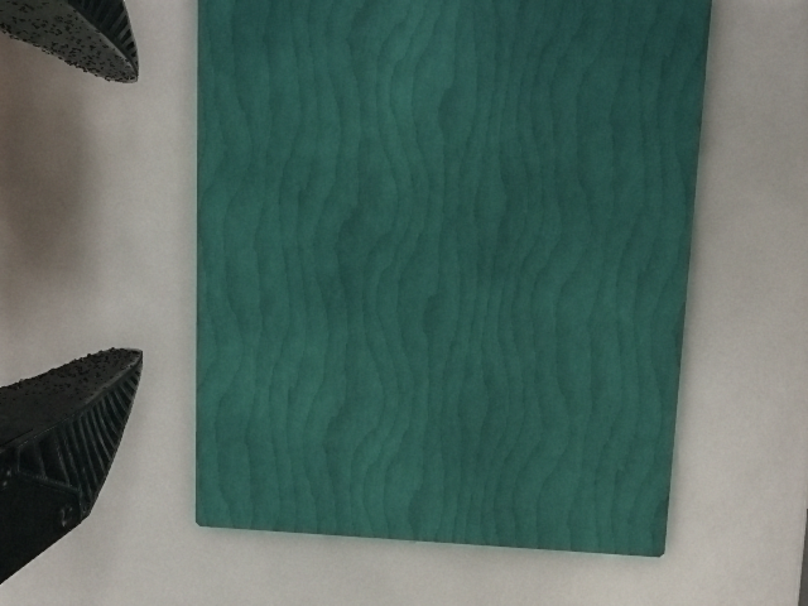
What is the Euclidean distance from the gripper fingertips to the surface at x=381, y=191 (centimeters)? -> 7
What's the straight-line gap from fingertip to the surface at x=554, y=469 (centimeters)? -> 15
Measure the sideways offset of the surface at x=605, y=85 from the jaws. Answer in centimeters. Use signs: + is right. -> +14
